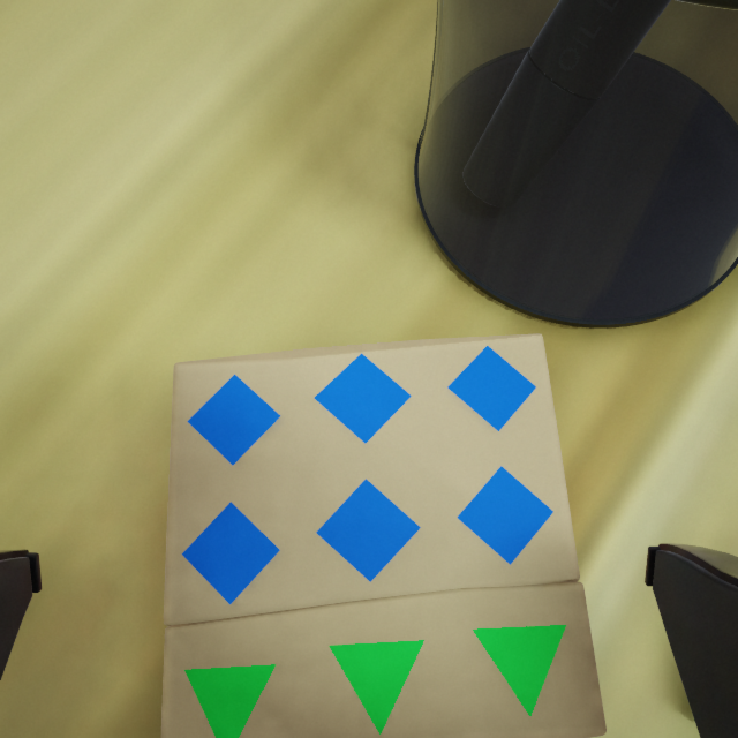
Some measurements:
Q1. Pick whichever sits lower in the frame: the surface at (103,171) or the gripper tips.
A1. The gripper tips.

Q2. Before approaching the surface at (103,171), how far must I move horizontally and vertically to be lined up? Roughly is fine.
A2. 0.06 meters to the left; 0.04 meters up.

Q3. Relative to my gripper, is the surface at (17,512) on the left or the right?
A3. Left.

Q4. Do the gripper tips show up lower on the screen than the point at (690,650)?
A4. No.

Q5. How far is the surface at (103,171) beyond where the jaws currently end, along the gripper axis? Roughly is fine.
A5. 0.12 meters.

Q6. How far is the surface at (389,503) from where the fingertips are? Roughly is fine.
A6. 0.01 meters.

